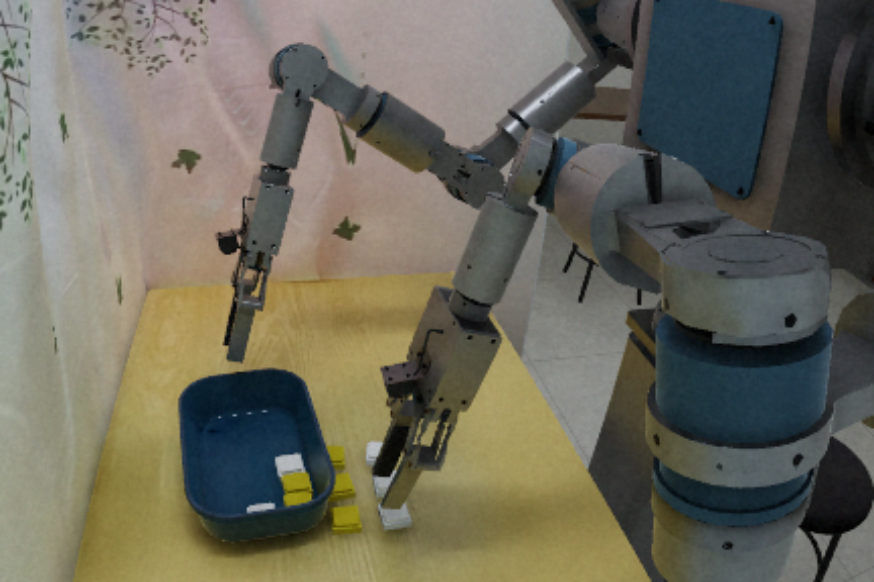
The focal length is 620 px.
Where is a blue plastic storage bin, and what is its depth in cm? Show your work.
Pixel: (219, 441)
Edges: (182, 464), (325, 445)
Apparent span = sqrt((325 - 182)**2 + (464 - 445)**2) = 144 px
Real span ~ 16.2 cm
Distance = focal length * real span / apparent span = 620 * 16.2 / 144 = 69.8 cm
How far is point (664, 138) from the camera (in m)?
0.598
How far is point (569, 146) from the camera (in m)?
0.467
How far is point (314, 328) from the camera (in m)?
0.997
